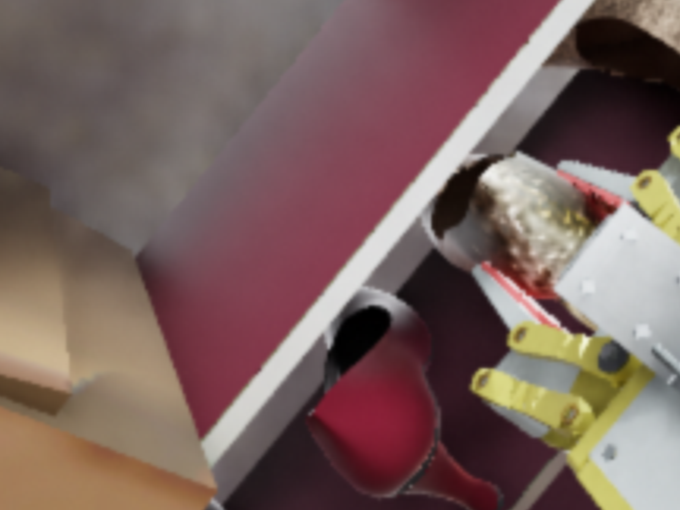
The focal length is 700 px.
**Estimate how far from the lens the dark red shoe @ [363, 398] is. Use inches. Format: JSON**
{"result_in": 11.9}

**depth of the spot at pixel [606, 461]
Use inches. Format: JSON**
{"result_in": 6.7}

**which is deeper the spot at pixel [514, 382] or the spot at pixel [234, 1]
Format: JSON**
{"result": "spot at pixel [234, 1]"}

